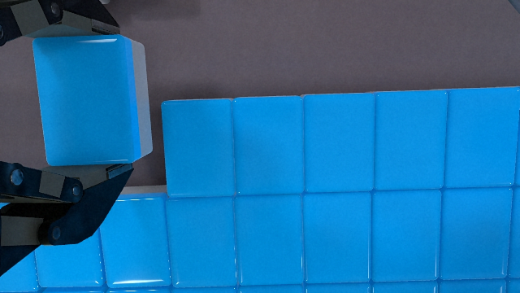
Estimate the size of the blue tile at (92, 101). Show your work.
Real span ≈ 5.1 cm
Edges: (87, 36), (98, 164)
Span in pixels = √((98 − 87)² + (164 − 36)²) = 128 px
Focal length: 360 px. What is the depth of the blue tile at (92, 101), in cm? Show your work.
Distance from the camera = focal length × real span / span in pixels = 360 × 5.1 / 128 = 14.3 cm
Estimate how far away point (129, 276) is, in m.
0.200
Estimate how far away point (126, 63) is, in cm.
14.3
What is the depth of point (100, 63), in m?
0.142
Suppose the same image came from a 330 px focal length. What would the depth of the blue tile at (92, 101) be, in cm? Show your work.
Distance from the camera = focal length × real span / span in pixels = 330 × 5.1 / 128 = 13.1 cm
